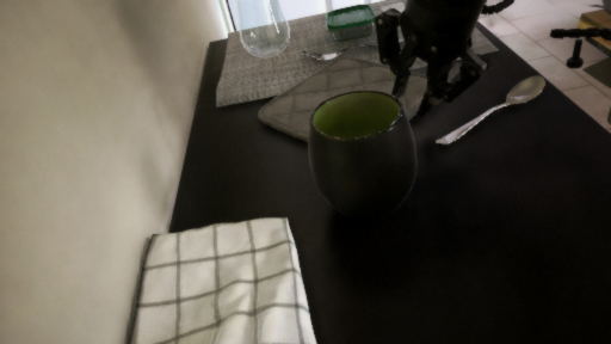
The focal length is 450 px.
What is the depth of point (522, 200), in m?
0.441
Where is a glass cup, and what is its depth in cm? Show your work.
Location: (273, 37)
Edge pixels: (240, 28), (289, 28)
Size in pixels = 289 - 240 = 49 px
Real size: about 8.7 cm
Distance from the camera = focal length * real size / size in pixels = 450 * 8.7 / 49 = 79.9 cm
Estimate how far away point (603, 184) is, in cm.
43.7
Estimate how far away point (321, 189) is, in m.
0.433
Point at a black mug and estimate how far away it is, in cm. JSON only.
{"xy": [378, 153], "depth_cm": 38.8}
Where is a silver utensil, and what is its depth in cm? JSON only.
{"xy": [532, 86], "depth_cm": 57.7}
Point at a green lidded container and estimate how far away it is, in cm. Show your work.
Location: (341, 35)
Edge pixels: (334, 35), (372, 30)
Size in pixels = sqrt((372 - 334)^2 + (35 - 30)^2) = 38 px
Real size: about 6.8 cm
Distance from the camera = focal length * real size / size in pixels = 450 * 6.8 / 38 = 80.5 cm
